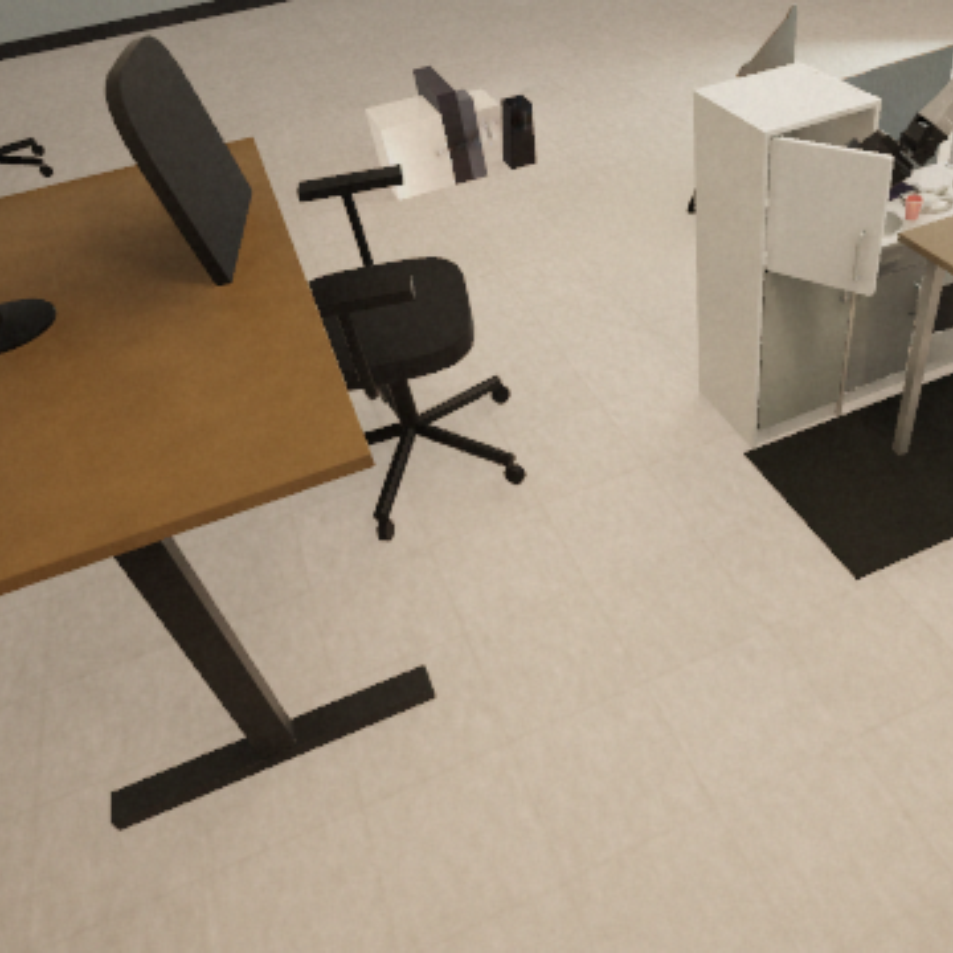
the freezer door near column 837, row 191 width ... 0.8 feet.
